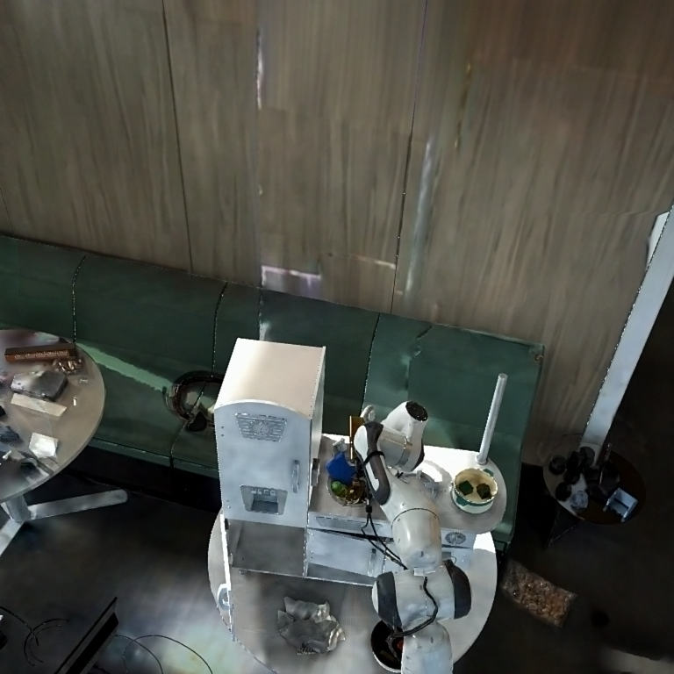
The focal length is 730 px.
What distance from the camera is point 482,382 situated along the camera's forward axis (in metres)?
3.27

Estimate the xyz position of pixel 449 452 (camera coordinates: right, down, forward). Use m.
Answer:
(0.357, 0.366, 2.304)

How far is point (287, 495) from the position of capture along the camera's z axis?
2.08m

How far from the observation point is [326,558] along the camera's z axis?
7.404 ft

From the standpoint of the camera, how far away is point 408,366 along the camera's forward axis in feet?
10.92

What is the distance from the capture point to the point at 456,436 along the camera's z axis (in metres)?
3.35

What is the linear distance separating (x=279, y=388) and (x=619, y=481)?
6.541 feet

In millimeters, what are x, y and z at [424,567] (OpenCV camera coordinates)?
(188, 497, 1570)

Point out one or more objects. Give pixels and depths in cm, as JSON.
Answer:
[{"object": "crumpled grey cloth", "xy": [305, 615], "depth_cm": 229.2}, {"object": "grey slab", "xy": [38, 387], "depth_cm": 302.6}, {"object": "cream pot", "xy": [476, 478], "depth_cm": 217.2}, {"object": "monitor", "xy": [92, 652], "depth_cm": 274.8}]

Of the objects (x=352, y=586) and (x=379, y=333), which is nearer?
(x=352, y=586)

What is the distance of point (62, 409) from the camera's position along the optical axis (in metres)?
2.96

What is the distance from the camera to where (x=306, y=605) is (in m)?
2.31

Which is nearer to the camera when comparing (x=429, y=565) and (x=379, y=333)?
(x=429, y=565)

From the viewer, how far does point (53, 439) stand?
9.326ft

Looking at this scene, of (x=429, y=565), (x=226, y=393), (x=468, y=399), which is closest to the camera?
(x=429, y=565)

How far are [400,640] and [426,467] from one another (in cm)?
55.8

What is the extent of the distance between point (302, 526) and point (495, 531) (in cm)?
115.8

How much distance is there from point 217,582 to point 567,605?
64.93 inches
